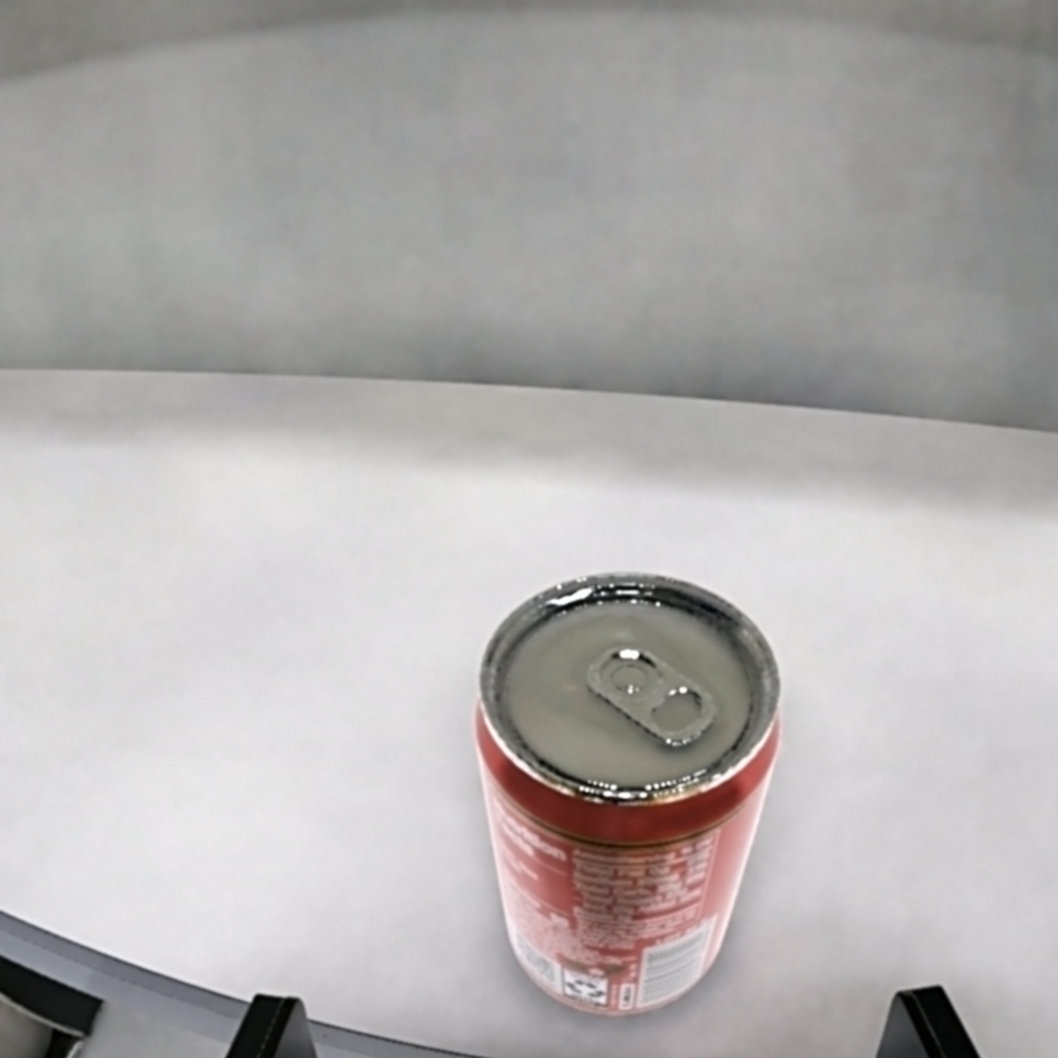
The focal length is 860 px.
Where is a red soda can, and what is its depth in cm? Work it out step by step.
Position in the image: (569, 721)
Edges: (485, 793), (765, 793)
Apparent span = 765 - 485 = 280 px
Real span ≈ 5.0 cm
Depth = focal length * real span / apparent span = 860 * 5.0 / 280 = 15.4 cm
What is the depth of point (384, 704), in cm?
27.7
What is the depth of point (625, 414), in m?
0.426
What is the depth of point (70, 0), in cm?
34.4
